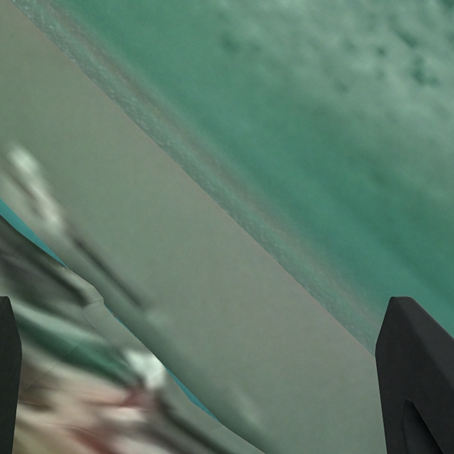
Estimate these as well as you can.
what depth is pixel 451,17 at 9.3 inches
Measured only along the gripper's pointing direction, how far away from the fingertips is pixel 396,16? 6.0 inches
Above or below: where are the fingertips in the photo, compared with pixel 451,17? below
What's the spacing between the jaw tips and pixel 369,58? 6.2 inches
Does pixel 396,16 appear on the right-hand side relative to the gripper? yes
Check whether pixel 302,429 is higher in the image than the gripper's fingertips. no
